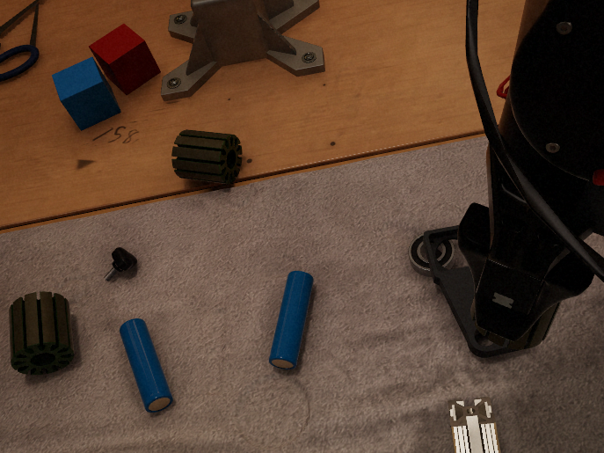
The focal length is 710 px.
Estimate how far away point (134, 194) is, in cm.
59.1
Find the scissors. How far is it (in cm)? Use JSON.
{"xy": [23, 67], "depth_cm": 71.3}
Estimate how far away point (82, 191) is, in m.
0.60
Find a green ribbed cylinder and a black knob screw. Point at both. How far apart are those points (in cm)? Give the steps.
Green ribbed cylinder: at (203, 149), depth: about 55.3 cm
Black knob screw: at (125, 258), depth: about 52.5 cm
Difference across the image: about 9.7 cm
Depth difference = 55.3 - 52.5 = 2.8 cm
Total distance = sqrt(difference across the image^2 + depth difference^2) = sqrt(9.7^2 + 2.8^2) = 10.1 cm
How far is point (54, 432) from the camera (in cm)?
46.9
